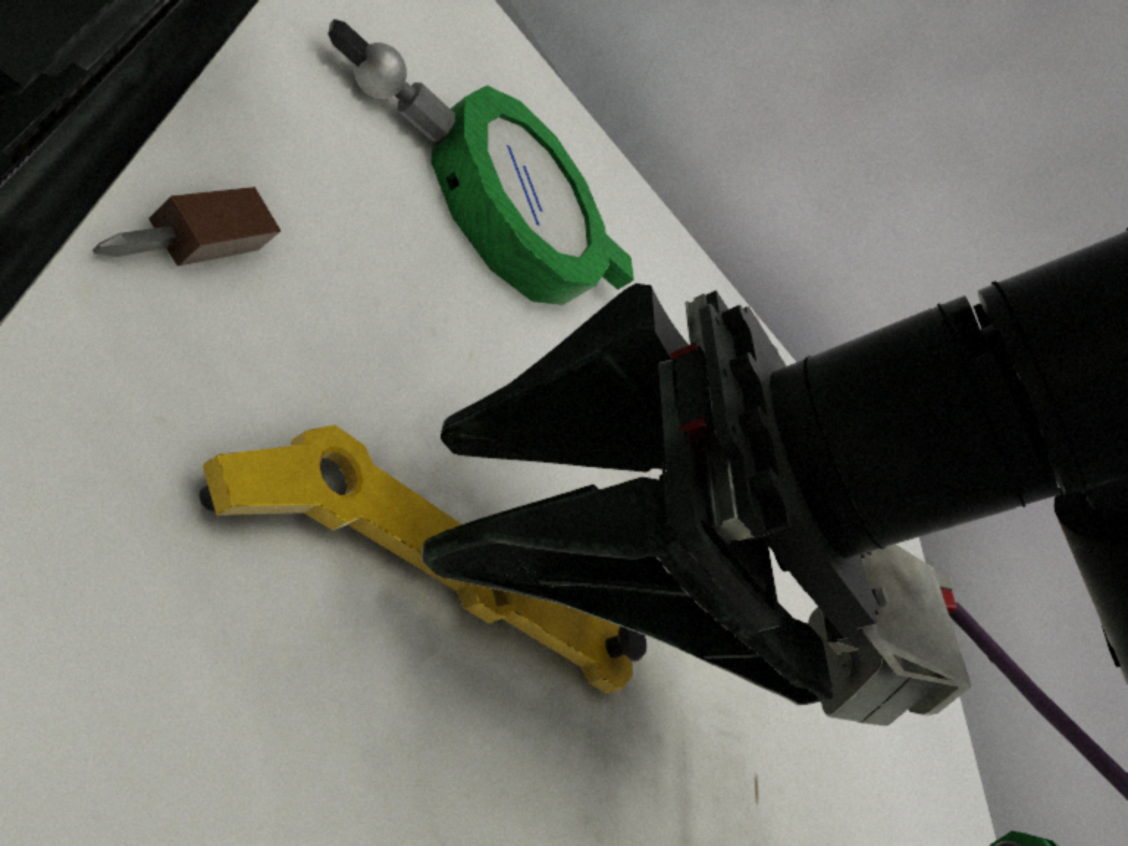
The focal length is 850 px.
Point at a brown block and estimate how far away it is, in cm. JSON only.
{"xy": [223, 218], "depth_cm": 25.1}
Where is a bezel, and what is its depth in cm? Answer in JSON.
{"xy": [551, 281], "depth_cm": 39.1}
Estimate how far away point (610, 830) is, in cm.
29.6
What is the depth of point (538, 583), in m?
0.244
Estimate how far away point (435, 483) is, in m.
0.297
